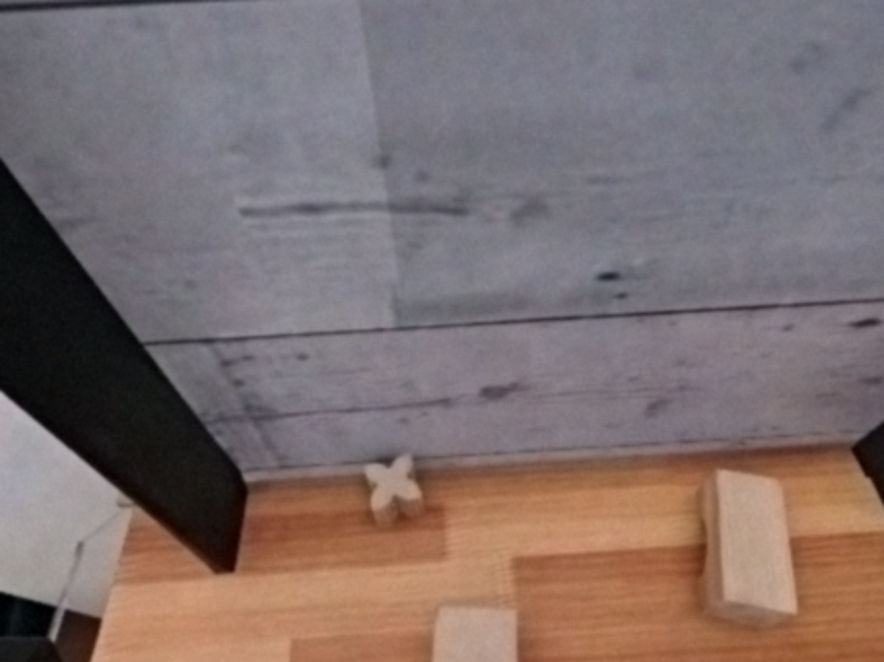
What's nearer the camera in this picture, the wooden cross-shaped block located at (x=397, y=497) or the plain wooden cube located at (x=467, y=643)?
plain wooden cube

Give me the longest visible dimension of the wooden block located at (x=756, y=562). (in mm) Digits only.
65

